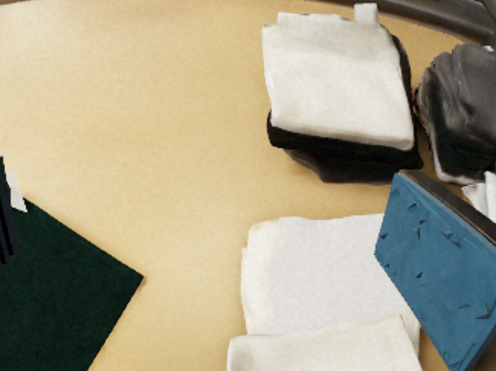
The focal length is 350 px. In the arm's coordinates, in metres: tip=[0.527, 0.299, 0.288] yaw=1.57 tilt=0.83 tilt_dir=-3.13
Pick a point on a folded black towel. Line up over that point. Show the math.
Folded black towel: at (301, 142)
Where the gripper would land: (203, 315)
Offset right in the picture ≈ 0.092 m
Offset up in the picture ≈ 0.160 m
Picture right, in the arm's axes = (cos(yaw), sin(yaw)) = (cos(1.57), sin(1.57)) = (0.001, 1.000)
Picture up, in the arm's axes = (-sin(yaw), cos(yaw)) = (-1.000, 0.001)
Move = offset right * picture right + offset up * picture up = 0.092 * (0.001, 1.000) + 0.160 * (-1.000, 0.001) = (-0.160, 0.092) m
Goal = tip + move = (0.527, 0.299) + (-0.160, 0.092) = (0.367, 0.391) m
Distance to move = sqrt((-0.160)^2 + 0.092^2) = 0.185 m
Already lined up (within 0.02 m)? 0.185 >= 0.02, so no
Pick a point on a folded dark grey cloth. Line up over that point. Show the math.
Folded dark grey cloth: at (486, 89)
Where the gripper would land: (203, 315)
Offset right in the picture ≈ 0.332 m
Offset up in the picture ≈ 0.230 m
Picture right, in the arm's axes = (cos(yaw), sin(yaw)) = (cos(1.57), sin(1.57)) = (0.001, 1.000)
Picture up, in the arm's axes = (-sin(yaw), cos(yaw)) = (-1.000, 0.001)
Move = offset right * picture right + offset up * picture up = 0.332 * (0.001, 1.000) + 0.230 * (-1.000, 0.001) = (-0.230, 0.332) m
Goal = tip + move = (0.527, 0.299) + (-0.230, 0.332) = (0.297, 0.631) m
Distance to move = sqrt((-0.230)^2 + 0.332^2) = 0.404 m
Already lined up (within 0.02 m)? 0.404 >= 0.02, so no
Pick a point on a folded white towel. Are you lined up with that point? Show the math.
Folded white towel: at (347, 63)
Where the gripper would land: (203, 315)
Offset right in the picture ≈ 0.147 m
Offset up in the picture ≈ 0.247 m
Picture right, in the arm's axes = (cos(yaw), sin(yaw)) = (cos(1.57), sin(1.57)) = (0.001, 1.000)
Picture up, in the arm's axes = (-sin(yaw), cos(yaw)) = (-1.000, 0.001)
Move = offset right * picture right + offset up * picture up = 0.147 * (0.001, 1.000) + 0.247 * (-1.000, 0.001) = (-0.247, 0.147) m
Goal = tip + move = (0.527, 0.299) + (-0.247, 0.147) = (0.280, 0.446) m
Distance to move = sqrt((-0.247)^2 + 0.147^2) = 0.287 m
Lined up (within 0.02 m)? 0.287 >= 0.02, so no
